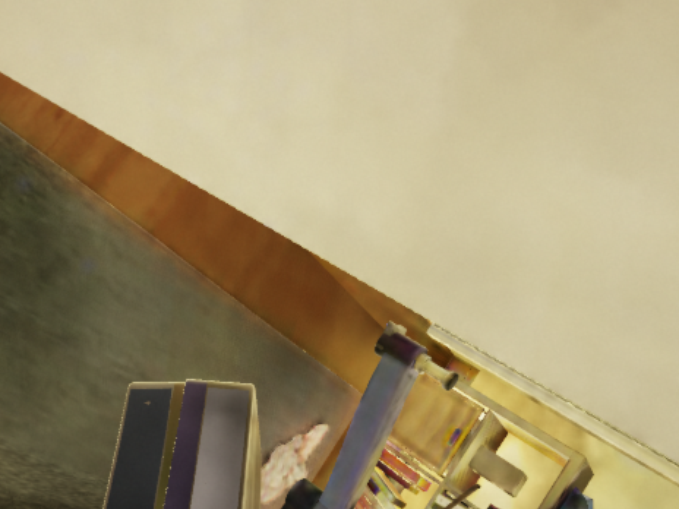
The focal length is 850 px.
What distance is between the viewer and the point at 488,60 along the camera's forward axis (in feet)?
0.33

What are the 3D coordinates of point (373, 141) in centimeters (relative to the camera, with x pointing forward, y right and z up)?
(11.8, 0.5, 1.6)

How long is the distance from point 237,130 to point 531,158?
0.178 feet

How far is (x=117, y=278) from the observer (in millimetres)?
1915

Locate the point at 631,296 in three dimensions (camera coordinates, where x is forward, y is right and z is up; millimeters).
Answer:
(102, 34, -5)

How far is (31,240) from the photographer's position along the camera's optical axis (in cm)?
167.1

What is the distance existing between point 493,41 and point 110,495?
0.209 ft

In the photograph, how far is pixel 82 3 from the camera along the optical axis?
15.1 cm

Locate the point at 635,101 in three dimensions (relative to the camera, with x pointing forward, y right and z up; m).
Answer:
(0.090, 0.031, 0.016)

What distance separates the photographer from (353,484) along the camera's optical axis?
61.4 centimetres

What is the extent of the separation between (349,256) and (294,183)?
1.4 centimetres

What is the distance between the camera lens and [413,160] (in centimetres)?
11.5

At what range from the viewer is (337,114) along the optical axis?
121mm

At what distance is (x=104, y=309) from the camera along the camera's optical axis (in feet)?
6.32

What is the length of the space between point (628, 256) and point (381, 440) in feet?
1.76

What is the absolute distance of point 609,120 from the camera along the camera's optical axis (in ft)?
0.30
